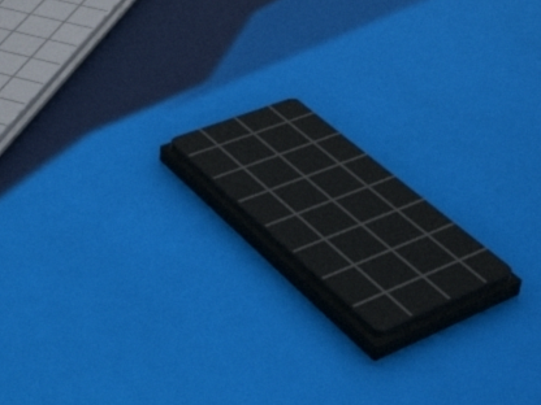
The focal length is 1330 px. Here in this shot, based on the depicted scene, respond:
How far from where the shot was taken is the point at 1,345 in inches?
8.17

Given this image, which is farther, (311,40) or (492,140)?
(311,40)

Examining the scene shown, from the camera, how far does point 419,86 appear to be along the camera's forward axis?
27.9 cm

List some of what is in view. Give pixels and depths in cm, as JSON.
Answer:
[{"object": "black toy block", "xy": [379, 249], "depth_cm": 22.5}]

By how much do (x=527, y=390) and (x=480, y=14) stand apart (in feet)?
0.394

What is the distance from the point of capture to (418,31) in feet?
0.975

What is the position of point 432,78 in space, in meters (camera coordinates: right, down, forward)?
(0.034, -0.026, 0.282)

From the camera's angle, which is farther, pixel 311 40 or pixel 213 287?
pixel 311 40

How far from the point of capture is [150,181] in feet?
0.805

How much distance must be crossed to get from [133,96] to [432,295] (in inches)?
3.25

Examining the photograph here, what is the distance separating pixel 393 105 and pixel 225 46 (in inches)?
1.57

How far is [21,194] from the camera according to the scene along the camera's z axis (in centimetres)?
23.9

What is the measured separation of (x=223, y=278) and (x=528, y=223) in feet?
0.192

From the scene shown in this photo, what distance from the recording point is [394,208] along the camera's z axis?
23.5 cm

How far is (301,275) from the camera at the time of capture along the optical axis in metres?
0.221

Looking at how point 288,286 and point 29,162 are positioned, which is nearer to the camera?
point 288,286

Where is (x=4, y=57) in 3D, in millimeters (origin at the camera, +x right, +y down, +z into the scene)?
(-54, -29, 268)

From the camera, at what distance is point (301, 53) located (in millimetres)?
286
